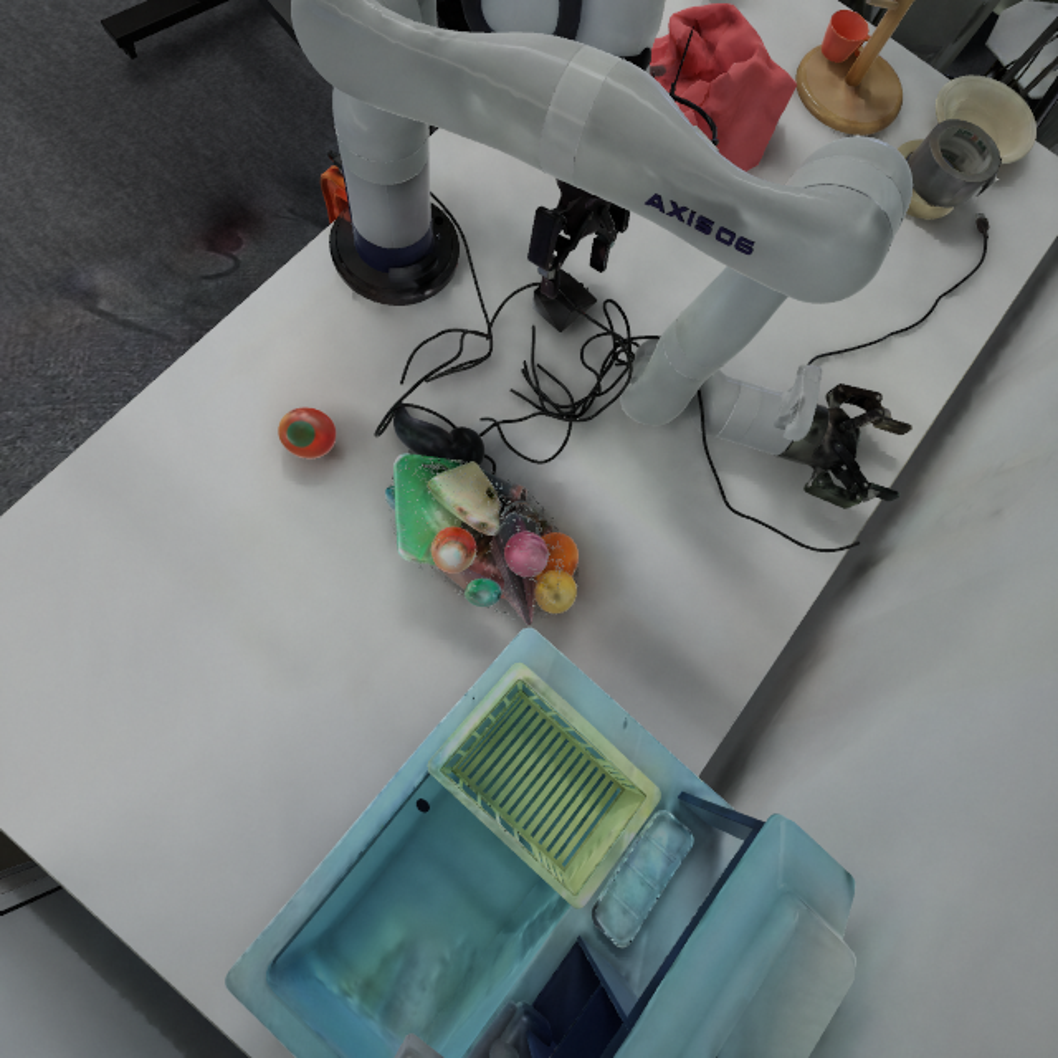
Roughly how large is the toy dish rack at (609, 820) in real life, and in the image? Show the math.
True span ~ 18.5 cm
Edge pixels: (471, 712), (621, 852)
Span in pixels = sqrt((621 - 471)**2 + (852 - 712)**2) = 205 px
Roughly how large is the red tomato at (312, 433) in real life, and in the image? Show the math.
True span ~ 6.1 cm
Edge pixels: (277, 433), (335, 433)
Span in pixels = 335 - 277 = 58 px
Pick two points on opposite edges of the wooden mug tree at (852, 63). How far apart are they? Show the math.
True span ~ 14.2 cm
Edge pixels: (801, 58), (892, 68)
Span in pixels = sqrt((892 - 801)**2 + (68 - 58)**2) = 92 px
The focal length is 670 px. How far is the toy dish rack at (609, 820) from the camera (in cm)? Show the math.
Depth = focal length * true span / span in pixels = 670 * 18.5 / 205 = 60.5 cm
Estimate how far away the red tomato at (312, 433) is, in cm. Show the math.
Depth = focal length * true span / span in pixels = 670 * 6.1 / 58 = 70.5 cm
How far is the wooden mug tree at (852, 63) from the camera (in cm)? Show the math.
Depth = focal length * true span / span in pixels = 670 * 14.2 / 92 = 103.4 cm
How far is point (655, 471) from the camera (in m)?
0.821
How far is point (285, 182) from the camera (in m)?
1.701
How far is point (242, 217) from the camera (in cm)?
166.3
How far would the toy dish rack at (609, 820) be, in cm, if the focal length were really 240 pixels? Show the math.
Depth = focal length * true span / span in pixels = 240 * 18.5 / 205 = 21.7 cm
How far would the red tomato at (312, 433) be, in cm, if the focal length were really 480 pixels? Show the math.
Depth = focal length * true span / span in pixels = 480 * 6.1 / 58 = 50.5 cm
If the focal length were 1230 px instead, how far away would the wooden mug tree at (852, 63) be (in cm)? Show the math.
Depth = focal length * true span / span in pixels = 1230 * 14.2 / 92 = 189.8 cm
